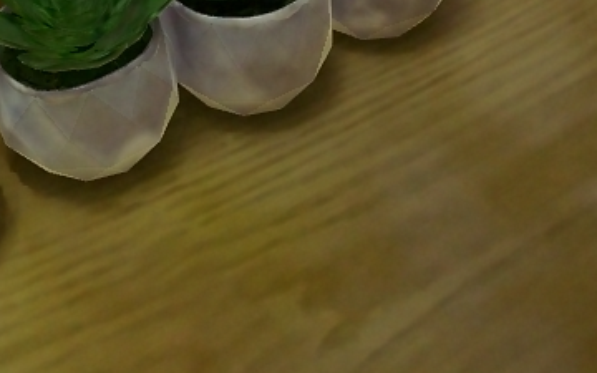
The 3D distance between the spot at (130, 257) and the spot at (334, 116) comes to 9.2 centimeters.
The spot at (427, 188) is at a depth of 35.6 centimeters.
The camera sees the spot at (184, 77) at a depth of 36.6 centimeters.
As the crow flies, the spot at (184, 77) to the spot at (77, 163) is 5.1 centimeters.
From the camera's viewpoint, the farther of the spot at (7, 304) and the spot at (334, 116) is the spot at (334, 116).
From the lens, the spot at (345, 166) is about 36.3 centimeters away.
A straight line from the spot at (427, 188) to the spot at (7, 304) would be 14.1 centimeters long.
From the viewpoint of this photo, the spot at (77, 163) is 34.1 centimeters away.
